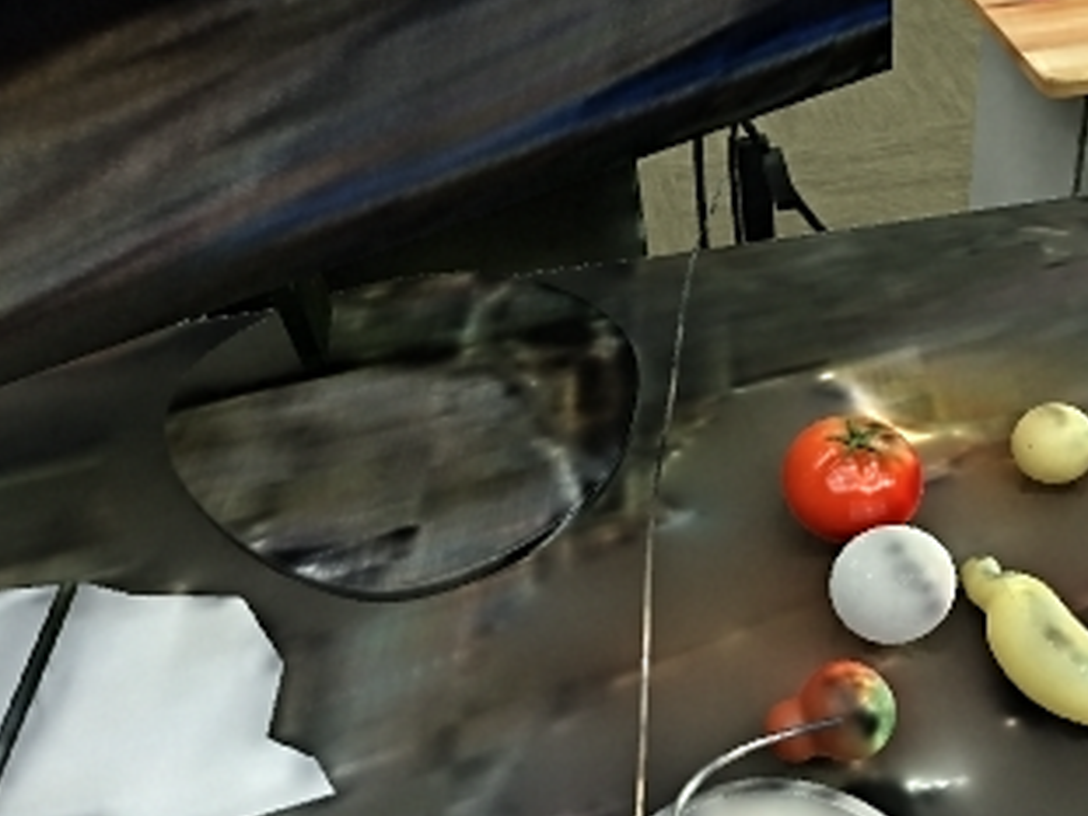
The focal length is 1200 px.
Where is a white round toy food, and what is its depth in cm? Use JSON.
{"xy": [914, 597], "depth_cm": 44.9}
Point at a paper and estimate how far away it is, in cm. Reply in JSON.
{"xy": [148, 705], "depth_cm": 47.7}
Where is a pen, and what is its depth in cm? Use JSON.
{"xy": [40, 660], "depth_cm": 49.1}
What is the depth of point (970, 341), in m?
0.62
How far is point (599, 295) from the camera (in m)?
0.68
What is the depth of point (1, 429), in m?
0.62
